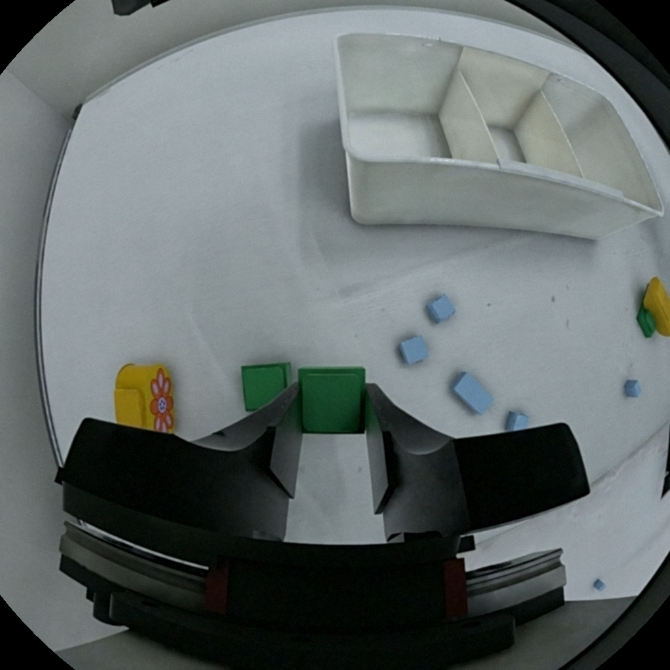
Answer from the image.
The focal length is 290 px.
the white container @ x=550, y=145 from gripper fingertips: 27.4 cm
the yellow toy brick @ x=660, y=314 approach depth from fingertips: 6.0 cm
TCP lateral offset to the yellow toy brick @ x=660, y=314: Right 35.9 cm
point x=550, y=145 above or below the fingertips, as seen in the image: Above
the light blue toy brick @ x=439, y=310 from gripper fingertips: 10.3 cm
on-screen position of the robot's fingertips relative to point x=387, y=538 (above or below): Above
